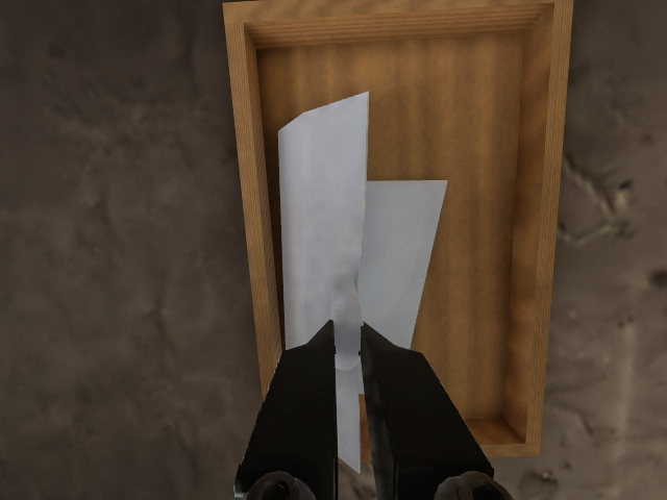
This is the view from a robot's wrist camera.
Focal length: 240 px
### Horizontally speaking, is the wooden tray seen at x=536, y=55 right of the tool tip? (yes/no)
Yes.

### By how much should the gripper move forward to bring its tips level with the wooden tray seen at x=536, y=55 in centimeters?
3.6 centimeters.

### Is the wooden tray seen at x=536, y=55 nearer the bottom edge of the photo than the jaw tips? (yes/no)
No.

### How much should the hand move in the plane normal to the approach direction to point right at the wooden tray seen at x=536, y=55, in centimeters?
9.1 centimeters right, 11.6 centimeters up.

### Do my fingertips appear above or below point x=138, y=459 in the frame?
Above.

